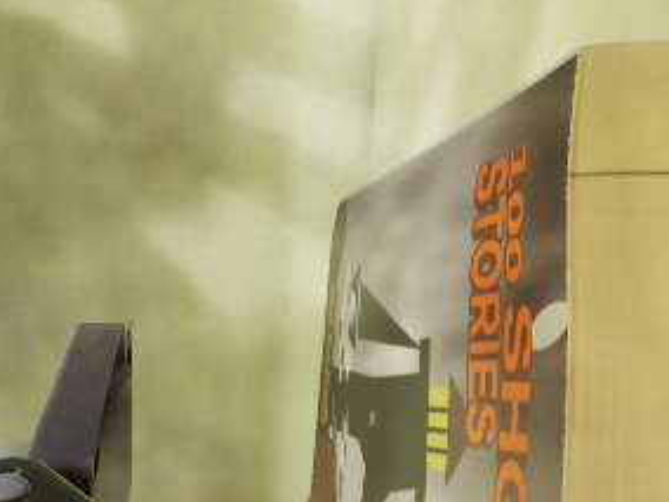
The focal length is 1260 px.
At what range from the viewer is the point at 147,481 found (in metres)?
0.396

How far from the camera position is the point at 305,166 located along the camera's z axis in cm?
41.2

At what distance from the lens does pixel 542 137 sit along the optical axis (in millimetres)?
202

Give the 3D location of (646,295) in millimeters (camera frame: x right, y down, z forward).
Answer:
(46, 7, 189)

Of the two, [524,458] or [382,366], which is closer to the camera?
[524,458]

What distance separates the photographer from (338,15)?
1.364ft

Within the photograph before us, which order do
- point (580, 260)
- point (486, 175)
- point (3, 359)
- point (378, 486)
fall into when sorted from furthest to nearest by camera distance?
point (3, 359)
point (378, 486)
point (486, 175)
point (580, 260)

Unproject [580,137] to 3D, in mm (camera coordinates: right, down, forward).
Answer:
(37, -17, 190)

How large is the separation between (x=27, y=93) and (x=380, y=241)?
148 mm

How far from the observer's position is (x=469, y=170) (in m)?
0.241

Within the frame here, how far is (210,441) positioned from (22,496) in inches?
11.61

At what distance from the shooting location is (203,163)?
404mm

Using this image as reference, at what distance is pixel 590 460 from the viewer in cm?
18.5

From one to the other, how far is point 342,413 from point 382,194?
5.8 cm

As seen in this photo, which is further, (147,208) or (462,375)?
(147,208)

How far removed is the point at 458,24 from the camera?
1.103ft
